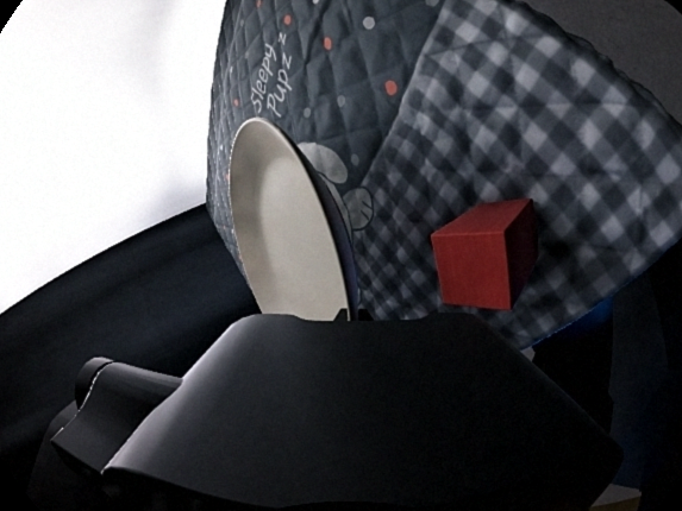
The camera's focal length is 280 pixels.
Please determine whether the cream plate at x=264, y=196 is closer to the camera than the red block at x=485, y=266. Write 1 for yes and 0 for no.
0
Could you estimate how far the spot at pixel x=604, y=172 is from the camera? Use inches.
3.3 in.
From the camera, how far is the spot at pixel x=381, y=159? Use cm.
18.2 cm.
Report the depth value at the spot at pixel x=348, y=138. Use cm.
19.6 cm.
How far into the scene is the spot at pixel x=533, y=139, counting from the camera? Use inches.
4.1 in.
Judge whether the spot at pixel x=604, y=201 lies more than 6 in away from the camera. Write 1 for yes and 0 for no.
0
